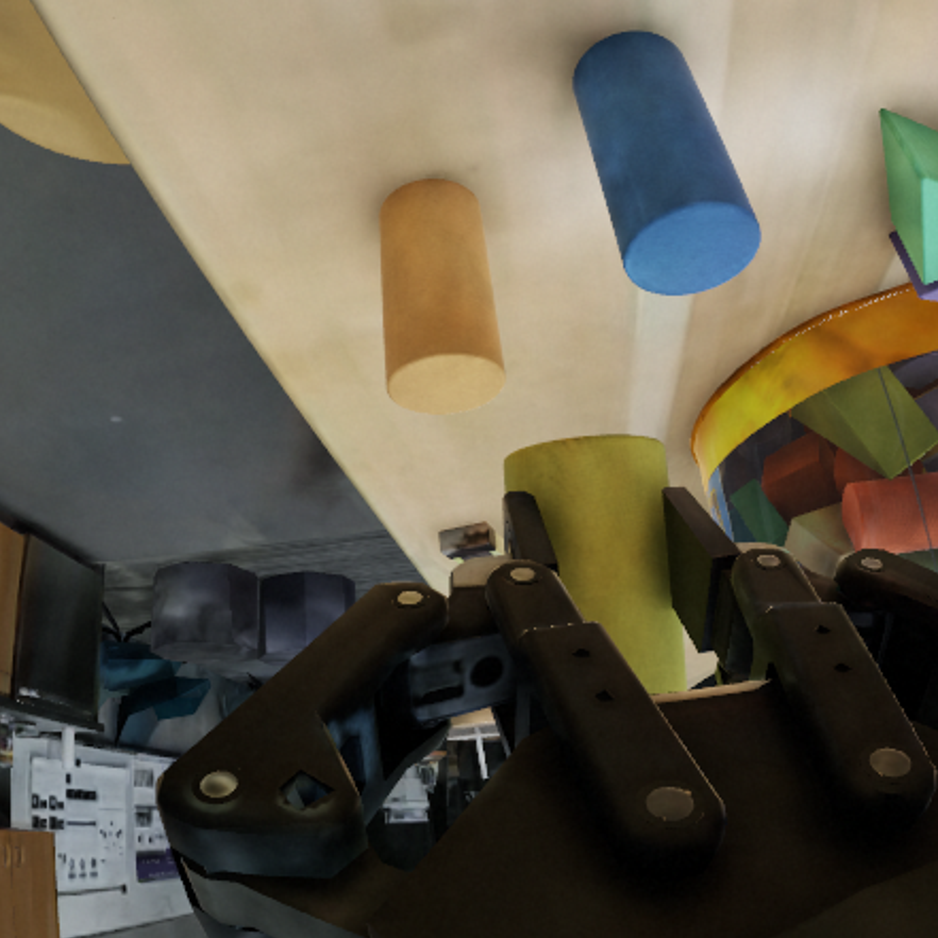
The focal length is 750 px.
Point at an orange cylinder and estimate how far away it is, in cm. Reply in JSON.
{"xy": [451, 249], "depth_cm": 24.3}
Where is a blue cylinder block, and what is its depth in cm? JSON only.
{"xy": [639, 79], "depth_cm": 19.7}
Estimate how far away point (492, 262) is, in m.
0.304
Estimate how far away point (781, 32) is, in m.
0.210
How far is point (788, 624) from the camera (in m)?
0.093
